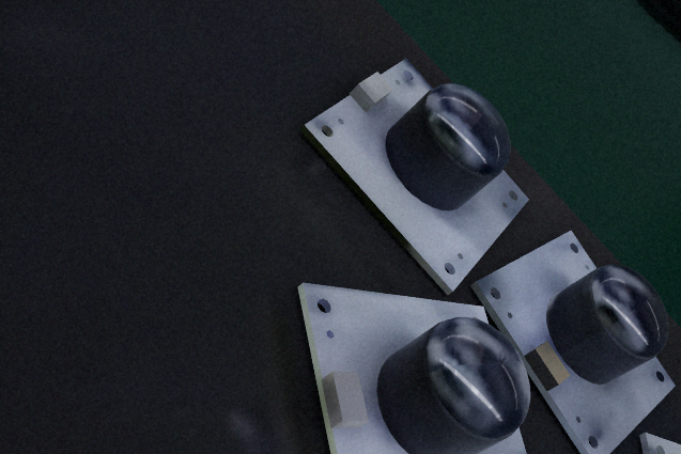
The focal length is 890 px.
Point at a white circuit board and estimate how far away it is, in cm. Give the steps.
Position in the image: (612, 358)
Opposite edges: (537, 249), (646, 415)
Size in the image = sqrt((646 - 537)^2 + (415 - 249)^2) = 199 px
Physical size: about 4.2 cm
Distance from the camera = focal length * physical size / size in the image = 890 * 4.2 / 199 = 18.8 cm
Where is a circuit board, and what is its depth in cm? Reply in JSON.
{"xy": [460, 155], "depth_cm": 16.4}
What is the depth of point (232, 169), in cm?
14.9
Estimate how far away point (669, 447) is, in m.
0.186
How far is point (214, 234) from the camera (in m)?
0.140
